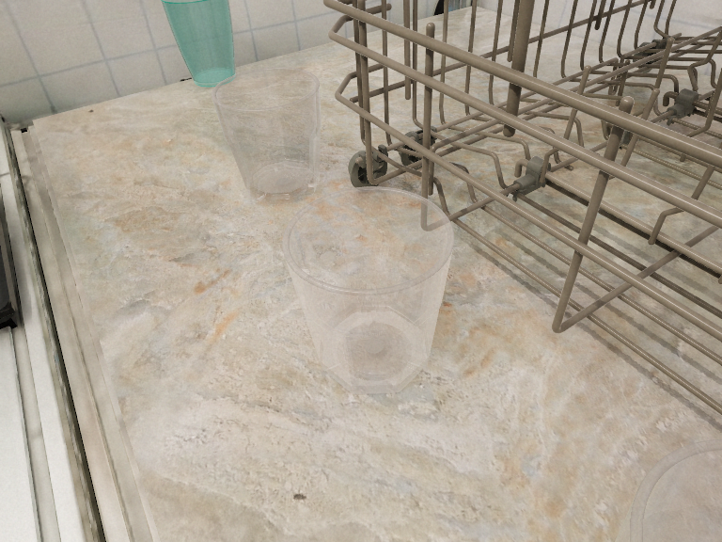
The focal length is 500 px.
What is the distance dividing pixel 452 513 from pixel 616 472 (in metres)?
0.08

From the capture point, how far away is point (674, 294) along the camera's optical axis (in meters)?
0.33

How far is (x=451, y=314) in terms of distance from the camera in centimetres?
32.3

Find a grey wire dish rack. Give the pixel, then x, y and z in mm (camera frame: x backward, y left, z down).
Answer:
(374, 169), at (-407, -11, -82)

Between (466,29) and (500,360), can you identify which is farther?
(466,29)

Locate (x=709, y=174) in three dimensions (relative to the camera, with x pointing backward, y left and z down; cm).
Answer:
(-26.1, -18.1, -5.0)

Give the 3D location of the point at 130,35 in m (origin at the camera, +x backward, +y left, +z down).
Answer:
(-0.642, 0.296, -0.302)

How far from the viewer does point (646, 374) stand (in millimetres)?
282

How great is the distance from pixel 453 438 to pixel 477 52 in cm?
56.7

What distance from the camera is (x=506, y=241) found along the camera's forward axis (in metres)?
0.38

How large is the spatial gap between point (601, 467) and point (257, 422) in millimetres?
176

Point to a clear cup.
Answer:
(349,301)

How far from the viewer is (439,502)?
0.24m

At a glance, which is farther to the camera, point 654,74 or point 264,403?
point 654,74

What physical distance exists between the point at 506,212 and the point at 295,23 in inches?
20.46

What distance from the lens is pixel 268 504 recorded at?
239mm

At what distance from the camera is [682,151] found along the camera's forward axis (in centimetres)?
16.1

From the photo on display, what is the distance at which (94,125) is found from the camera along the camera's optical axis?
563 mm

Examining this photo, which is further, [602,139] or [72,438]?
[602,139]
